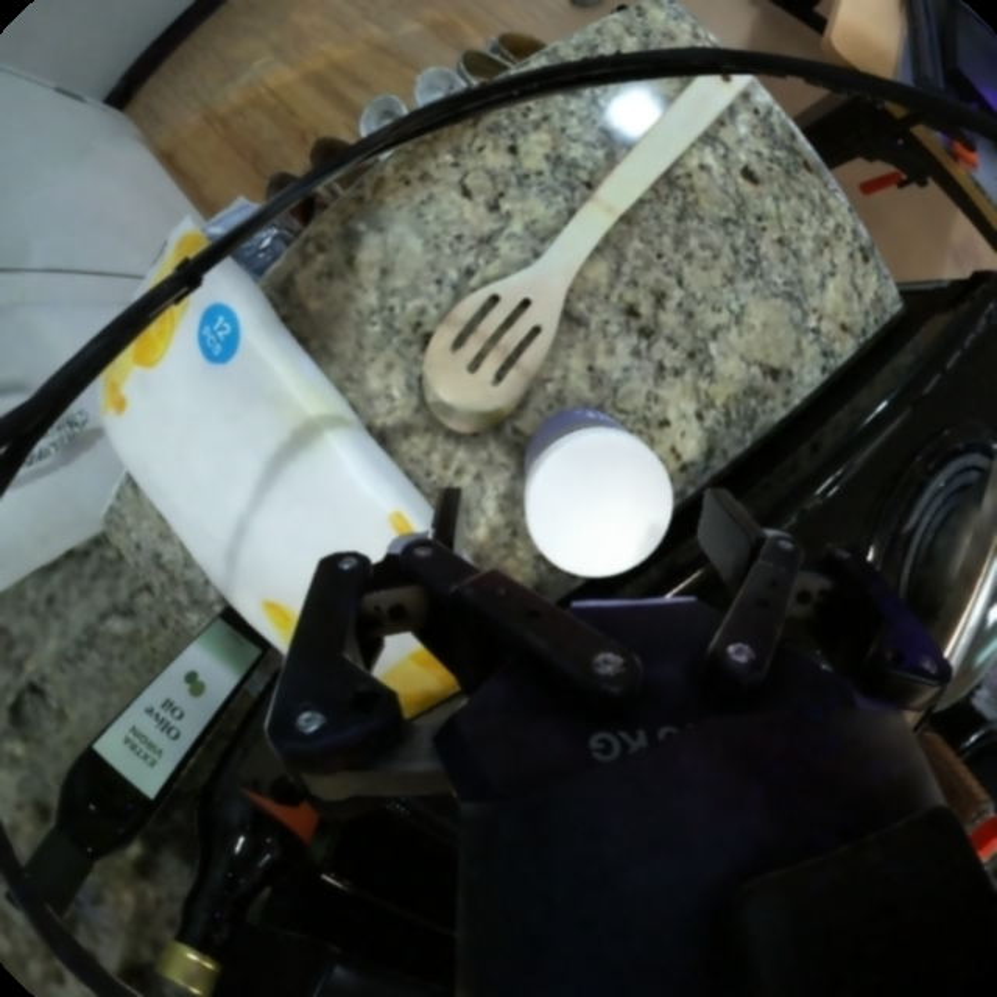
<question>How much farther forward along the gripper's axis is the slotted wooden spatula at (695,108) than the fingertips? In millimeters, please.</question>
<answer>Around 122 mm</answer>
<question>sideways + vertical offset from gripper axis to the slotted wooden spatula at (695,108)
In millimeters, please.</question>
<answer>87 mm to the right / 200 mm up</answer>
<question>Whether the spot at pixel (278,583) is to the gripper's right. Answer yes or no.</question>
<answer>No</answer>
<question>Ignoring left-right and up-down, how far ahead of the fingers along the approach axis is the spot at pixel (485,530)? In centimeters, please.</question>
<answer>Around 9.6 cm</answer>
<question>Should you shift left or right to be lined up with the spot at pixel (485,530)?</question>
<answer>Left</answer>
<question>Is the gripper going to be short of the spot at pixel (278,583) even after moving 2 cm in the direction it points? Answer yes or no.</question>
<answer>Yes</answer>
